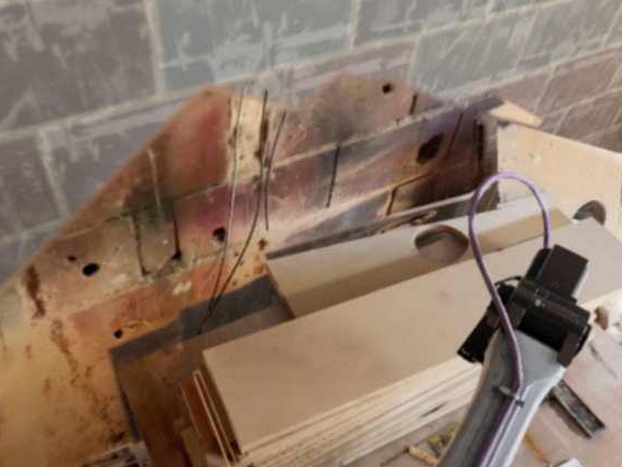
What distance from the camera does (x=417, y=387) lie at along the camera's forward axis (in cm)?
88.2

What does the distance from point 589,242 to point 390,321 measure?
0.45m

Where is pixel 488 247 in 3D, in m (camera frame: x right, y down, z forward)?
(0.408, 0.032, 1.265)

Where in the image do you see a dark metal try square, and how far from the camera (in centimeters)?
(593, 423), 101.0 centimeters

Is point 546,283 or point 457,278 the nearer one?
point 546,283

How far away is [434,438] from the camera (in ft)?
3.17

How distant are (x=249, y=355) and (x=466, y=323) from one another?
1.147 ft

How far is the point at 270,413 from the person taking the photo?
0.74 meters

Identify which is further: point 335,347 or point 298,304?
point 298,304

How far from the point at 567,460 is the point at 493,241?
1.972 ft

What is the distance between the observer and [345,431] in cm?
85.7

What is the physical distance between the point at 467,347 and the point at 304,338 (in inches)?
9.90

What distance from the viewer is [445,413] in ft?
3.27

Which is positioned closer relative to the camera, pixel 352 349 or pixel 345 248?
pixel 352 349

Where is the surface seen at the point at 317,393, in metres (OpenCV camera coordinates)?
(0.009, 0.225, 0.765)

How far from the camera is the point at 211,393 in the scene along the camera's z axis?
2.583ft

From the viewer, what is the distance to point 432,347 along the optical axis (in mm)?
838

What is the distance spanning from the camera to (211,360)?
783 millimetres
